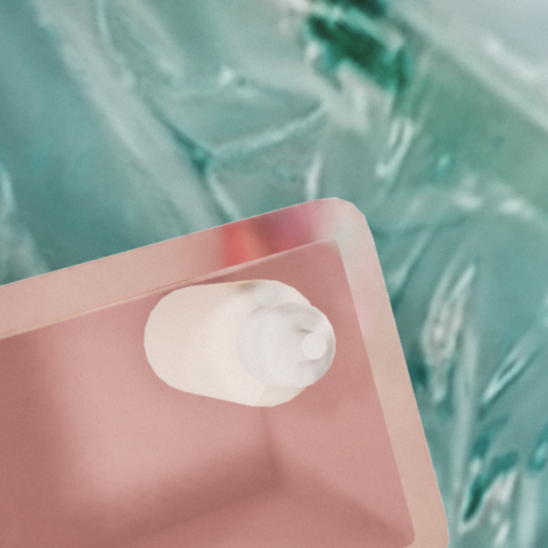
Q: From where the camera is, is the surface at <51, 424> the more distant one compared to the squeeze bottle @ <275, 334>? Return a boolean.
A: true
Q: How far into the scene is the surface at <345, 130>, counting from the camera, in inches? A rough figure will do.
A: 15 inches
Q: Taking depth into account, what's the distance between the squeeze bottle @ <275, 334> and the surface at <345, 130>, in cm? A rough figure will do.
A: 14 centimetres
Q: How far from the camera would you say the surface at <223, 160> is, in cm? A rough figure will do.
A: 37 centimetres
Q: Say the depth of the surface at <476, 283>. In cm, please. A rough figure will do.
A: 41 centimetres
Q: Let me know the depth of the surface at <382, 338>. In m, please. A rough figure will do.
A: 0.30 metres
